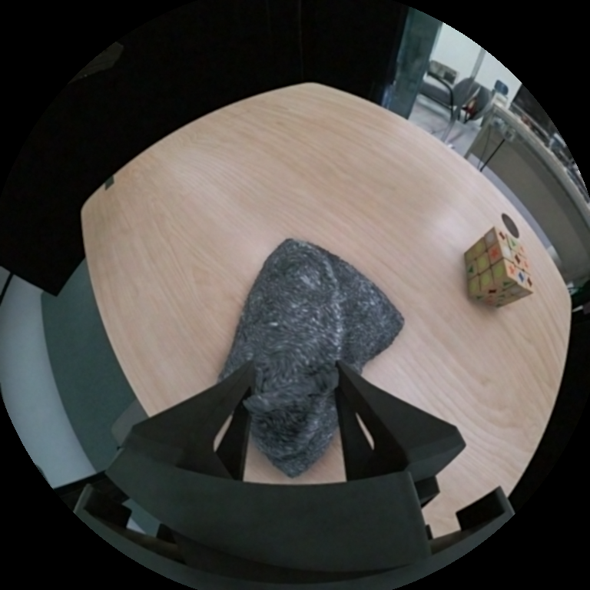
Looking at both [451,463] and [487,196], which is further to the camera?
[487,196]

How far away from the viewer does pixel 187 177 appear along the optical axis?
22.4 centimetres

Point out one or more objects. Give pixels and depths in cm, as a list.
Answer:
- grey cloth (308, 312): 13.4 cm
- wooden puzzle cube (504, 279): 12.1 cm

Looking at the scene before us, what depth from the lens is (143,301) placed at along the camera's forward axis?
0.561 feet

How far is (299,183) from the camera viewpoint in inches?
8.41

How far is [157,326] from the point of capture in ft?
0.54

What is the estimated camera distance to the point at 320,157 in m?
0.23

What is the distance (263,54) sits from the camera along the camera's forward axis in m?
0.66

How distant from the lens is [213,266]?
0.18 metres

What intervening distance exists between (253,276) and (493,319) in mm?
259

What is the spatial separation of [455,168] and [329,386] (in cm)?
39.0

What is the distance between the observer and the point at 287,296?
0.14 metres

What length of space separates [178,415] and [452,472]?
0.24 m

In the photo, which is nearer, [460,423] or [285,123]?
[460,423]

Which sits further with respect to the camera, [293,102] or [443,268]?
[293,102]

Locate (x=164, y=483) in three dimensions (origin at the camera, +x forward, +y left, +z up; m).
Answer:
(0.026, 0.027, -0.040)

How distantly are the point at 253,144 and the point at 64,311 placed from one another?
5.561 ft

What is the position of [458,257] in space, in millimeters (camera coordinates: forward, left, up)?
(186, -180, 41)
